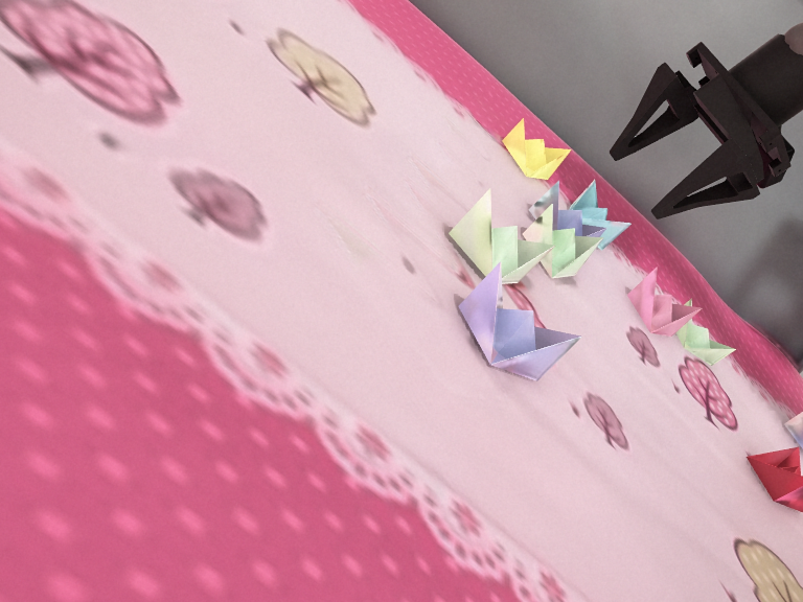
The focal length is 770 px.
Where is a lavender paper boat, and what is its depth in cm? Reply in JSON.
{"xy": [543, 346], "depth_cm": 36.7}
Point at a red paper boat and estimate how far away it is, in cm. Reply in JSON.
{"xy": [781, 489], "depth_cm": 51.0}
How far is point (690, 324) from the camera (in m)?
0.62
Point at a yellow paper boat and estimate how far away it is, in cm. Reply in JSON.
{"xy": [540, 158], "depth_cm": 62.0}
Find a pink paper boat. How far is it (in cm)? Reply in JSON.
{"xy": [666, 322], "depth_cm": 58.8}
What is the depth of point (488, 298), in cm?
34.6
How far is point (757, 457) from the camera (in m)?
0.54
